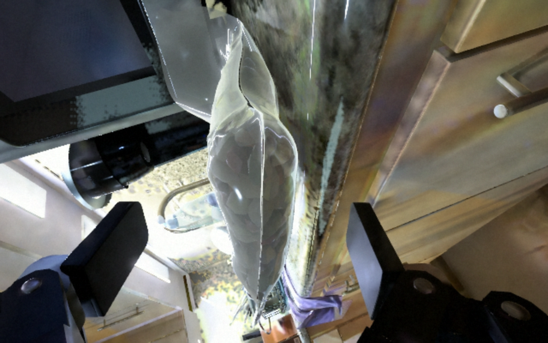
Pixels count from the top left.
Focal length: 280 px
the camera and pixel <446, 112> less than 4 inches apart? no
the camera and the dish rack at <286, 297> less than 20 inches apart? no
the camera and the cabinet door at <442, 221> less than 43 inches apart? yes
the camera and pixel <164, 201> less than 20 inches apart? no
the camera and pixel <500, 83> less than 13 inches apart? yes
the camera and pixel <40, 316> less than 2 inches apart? no
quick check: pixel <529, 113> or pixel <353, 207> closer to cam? pixel <353, 207>
